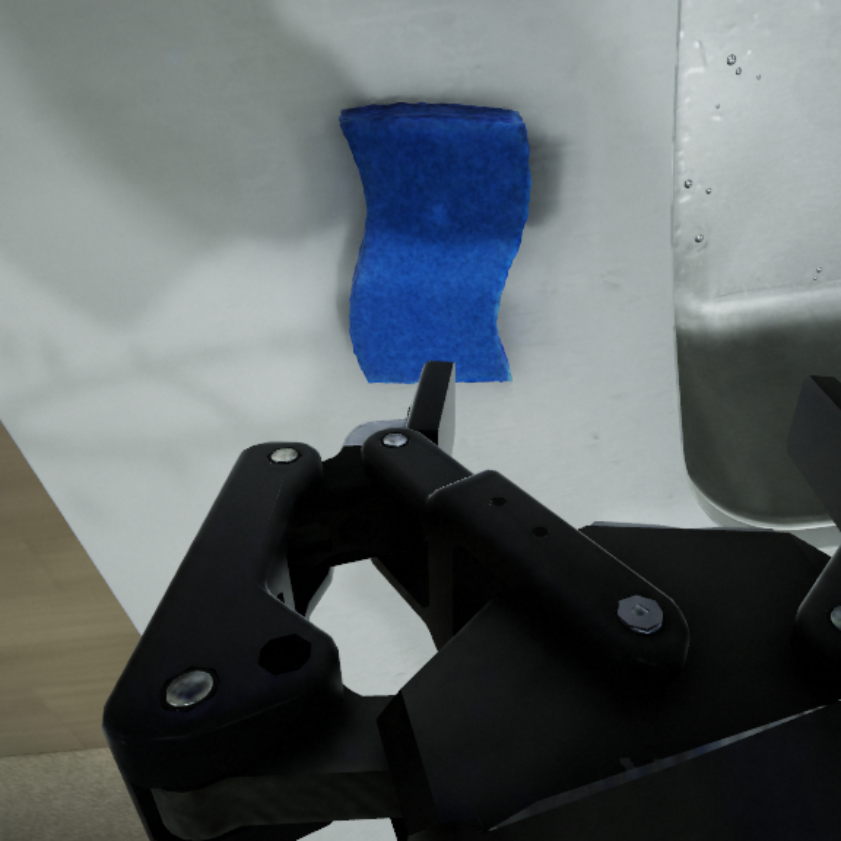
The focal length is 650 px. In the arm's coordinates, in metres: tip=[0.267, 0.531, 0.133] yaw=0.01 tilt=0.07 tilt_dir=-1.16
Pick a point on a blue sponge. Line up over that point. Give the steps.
Blue sponge: at (462, 183)
Where the gripper would land: (568, 234)
Gap right in the picture ≈ -0.046 m
Gap up in the picture ≈ 0.025 m
Picture right, in the arm's axes = (cos(yaw), sin(yaw)) = (cos(0.01), sin(0.01)) = (1.000, 0.010)
Picture up, in the arm's axes = (-sin(yaw), cos(yaw)) = (-0.010, 1.000)
Move = gap right · picture right + gap up · picture up = -0.046 · (1.000, 0.010) + 0.025 · (-0.010, 1.000) = (-0.046, 0.025) m
Target = tip + move = (0.267, 0.531) + (-0.046, 0.025) = (0.221, 0.556) m
Distance to move = √((-0.046)² + 0.025²) = 0.052 m
Lined up already (within 0.02 m)? 0.052 ≥ 0.02, so no
